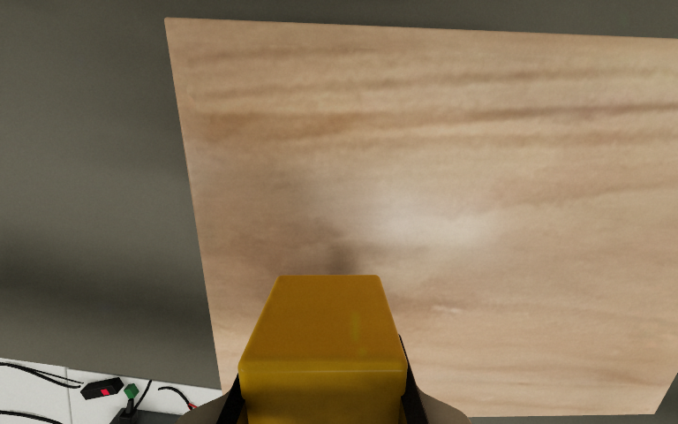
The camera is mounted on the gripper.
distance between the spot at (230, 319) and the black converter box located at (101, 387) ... 49.9 cm
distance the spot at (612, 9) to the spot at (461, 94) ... 36.8 cm
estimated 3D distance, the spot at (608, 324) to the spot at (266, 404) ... 23.2 cm
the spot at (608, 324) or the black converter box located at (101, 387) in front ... the spot at (608, 324)
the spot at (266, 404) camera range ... 7.2 cm
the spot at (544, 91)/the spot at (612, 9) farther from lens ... the spot at (612, 9)
